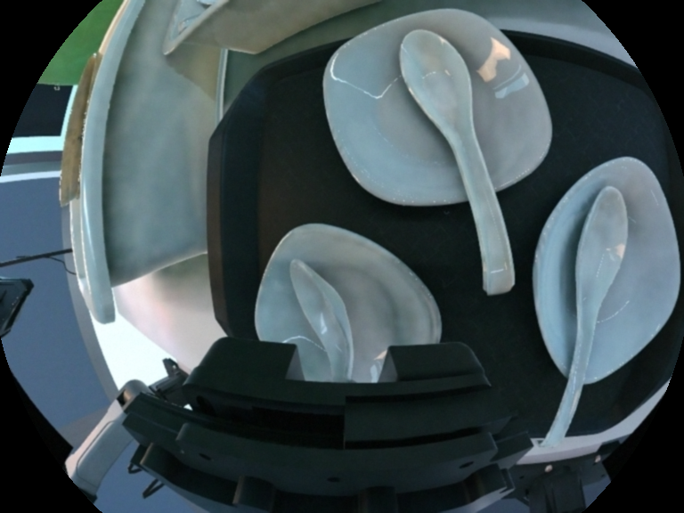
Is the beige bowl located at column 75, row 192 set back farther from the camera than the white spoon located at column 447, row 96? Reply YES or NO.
YES

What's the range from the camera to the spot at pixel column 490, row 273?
It's about 9.1 cm away.

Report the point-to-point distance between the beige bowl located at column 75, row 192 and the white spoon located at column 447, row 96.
Close to 41.6 cm.

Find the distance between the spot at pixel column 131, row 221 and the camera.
The camera is 12.5 cm from the spot at pixel column 131, row 221.

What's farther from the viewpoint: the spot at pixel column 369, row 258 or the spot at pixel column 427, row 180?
The spot at pixel column 369, row 258.

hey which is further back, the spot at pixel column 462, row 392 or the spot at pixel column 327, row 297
The more distant is the spot at pixel column 327, row 297.

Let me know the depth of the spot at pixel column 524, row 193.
11.6 cm.

